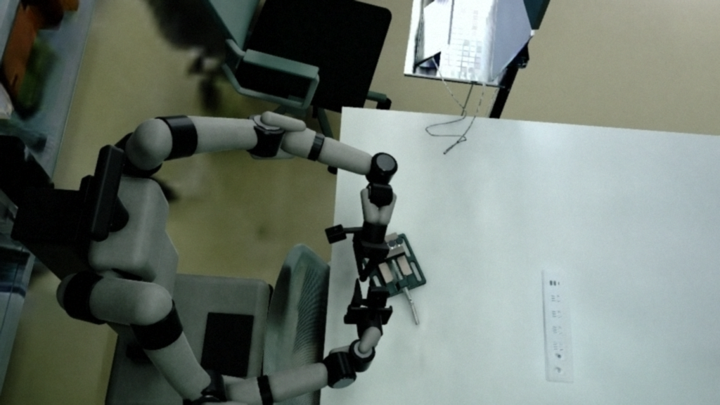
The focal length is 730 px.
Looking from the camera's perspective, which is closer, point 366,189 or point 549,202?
point 366,189

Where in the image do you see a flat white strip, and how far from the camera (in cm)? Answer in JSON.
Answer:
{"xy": [560, 341], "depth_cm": 186.6}

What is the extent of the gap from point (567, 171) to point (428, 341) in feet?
2.104

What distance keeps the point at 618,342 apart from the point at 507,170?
546 mm

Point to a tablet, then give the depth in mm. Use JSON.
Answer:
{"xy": [436, 22], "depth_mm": 2039}

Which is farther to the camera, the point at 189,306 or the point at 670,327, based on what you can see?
the point at 189,306

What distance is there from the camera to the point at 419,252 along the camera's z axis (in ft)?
6.394

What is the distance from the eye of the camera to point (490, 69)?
2064 mm

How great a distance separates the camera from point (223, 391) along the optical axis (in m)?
1.482

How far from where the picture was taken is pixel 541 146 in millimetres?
2100

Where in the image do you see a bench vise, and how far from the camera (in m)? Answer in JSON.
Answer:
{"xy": [382, 277], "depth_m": 1.893}

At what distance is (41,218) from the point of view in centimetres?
141.3

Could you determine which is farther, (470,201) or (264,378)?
(470,201)

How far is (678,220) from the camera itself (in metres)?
2.024

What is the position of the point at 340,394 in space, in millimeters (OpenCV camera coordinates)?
(-47, 468, 1788)

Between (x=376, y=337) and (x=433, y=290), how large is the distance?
35.2 cm

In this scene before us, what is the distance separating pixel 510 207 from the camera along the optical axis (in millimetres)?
2016

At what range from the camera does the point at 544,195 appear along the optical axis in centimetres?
203.6

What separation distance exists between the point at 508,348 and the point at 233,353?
930mm

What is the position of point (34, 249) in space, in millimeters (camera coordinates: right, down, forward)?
(-649, 93, 1460)
